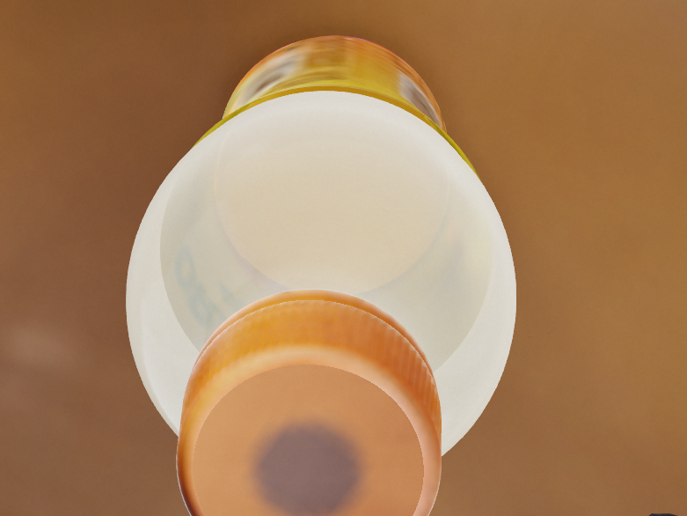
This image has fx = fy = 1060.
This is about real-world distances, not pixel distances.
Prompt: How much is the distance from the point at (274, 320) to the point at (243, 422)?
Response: 1.3 cm

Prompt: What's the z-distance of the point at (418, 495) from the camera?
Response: 12.0 cm

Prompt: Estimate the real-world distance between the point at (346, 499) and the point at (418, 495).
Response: 0.8 cm

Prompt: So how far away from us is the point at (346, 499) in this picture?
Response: 12.0 cm

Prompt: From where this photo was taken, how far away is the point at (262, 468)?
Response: 11.9 cm

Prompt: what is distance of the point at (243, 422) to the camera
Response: 11.7 cm

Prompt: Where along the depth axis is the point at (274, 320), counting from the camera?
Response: 12.3 cm

